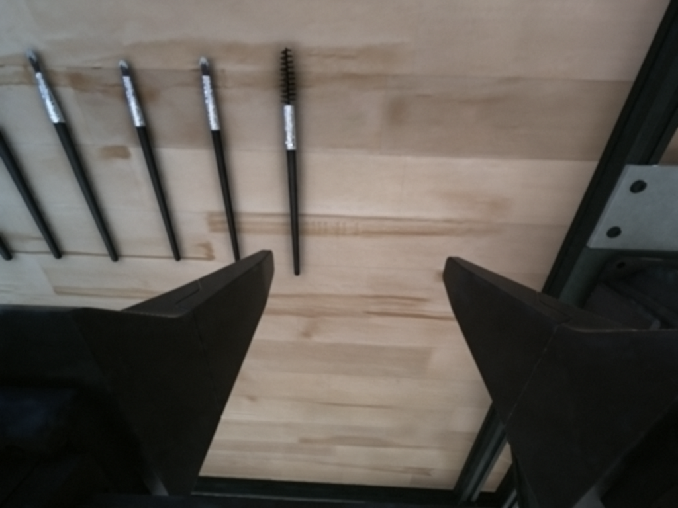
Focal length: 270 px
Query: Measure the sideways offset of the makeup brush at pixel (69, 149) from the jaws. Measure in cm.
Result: Close to 19.4 centimeters to the left.
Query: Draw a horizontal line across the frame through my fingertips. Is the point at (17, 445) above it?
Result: No.
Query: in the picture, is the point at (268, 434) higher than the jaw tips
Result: No.
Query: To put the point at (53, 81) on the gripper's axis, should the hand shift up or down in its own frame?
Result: Move the gripper up.
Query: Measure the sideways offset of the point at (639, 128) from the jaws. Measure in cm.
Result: Close to 16.3 centimeters to the right.
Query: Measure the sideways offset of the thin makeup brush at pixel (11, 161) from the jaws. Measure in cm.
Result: Close to 24.1 centimeters to the left.
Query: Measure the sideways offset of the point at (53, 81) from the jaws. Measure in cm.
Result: Close to 19.1 centimeters to the left.
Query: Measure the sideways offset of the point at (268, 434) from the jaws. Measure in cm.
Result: Close to 9.9 centimeters to the left.
